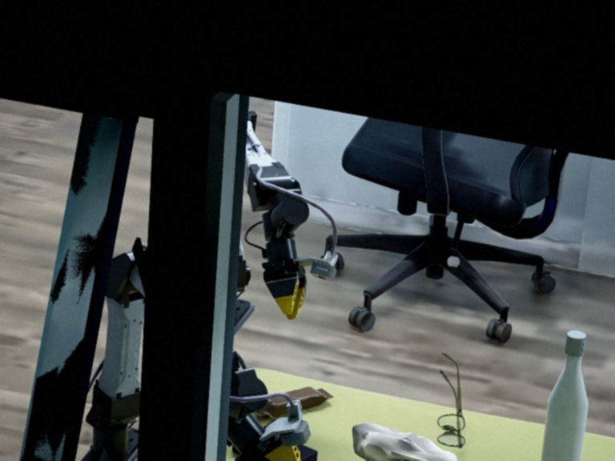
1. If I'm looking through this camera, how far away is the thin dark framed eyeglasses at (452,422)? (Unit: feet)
Its depth is about 14.2 ft.
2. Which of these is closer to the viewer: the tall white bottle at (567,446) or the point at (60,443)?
Going with the point at (60,443).
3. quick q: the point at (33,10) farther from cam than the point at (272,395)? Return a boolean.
false
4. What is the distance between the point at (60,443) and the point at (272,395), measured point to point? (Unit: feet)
2.0 ft
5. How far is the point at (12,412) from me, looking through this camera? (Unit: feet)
19.1 ft, roughly.
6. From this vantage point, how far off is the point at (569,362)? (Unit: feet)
The camera is 13.0 ft from the point at (569,362).
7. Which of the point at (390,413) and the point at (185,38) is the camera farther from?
That's the point at (390,413).
